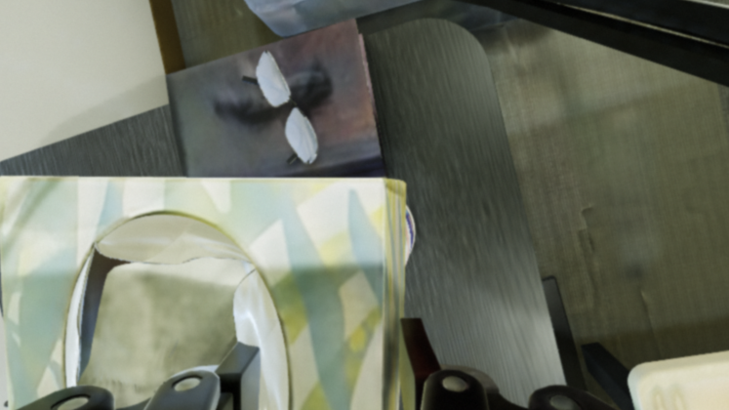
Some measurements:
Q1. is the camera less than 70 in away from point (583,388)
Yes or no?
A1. Yes.

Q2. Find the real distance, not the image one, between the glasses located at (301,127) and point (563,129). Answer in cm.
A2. Around 95.7 cm, point to point.

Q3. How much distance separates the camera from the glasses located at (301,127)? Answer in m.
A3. I'd estimate 0.362 m.

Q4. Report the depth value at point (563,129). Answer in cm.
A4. About 103.4 cm from the camera.

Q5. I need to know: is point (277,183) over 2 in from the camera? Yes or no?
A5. Yes.

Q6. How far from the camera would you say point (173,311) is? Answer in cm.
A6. That's 9.5 cm.

